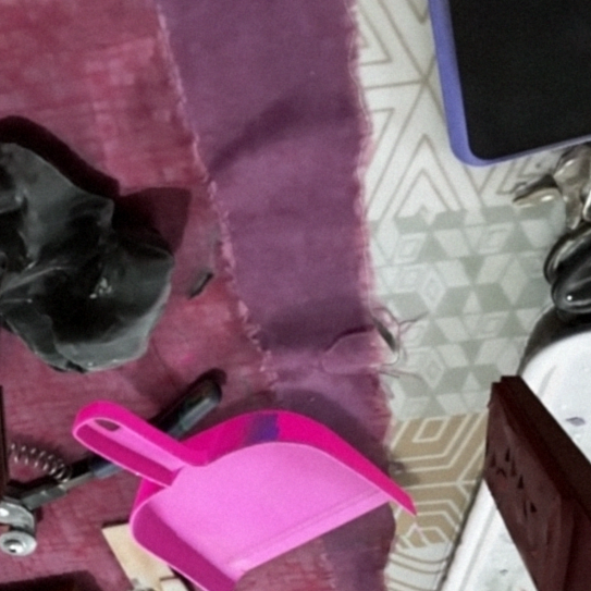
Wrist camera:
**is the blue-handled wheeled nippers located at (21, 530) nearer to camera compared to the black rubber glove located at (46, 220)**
no

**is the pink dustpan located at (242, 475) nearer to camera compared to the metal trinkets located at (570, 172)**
no

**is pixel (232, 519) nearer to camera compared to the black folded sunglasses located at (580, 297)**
no

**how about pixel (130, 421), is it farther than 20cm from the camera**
yes

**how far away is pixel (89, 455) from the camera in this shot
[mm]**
~543mm

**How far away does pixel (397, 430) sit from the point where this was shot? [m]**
~0.543m

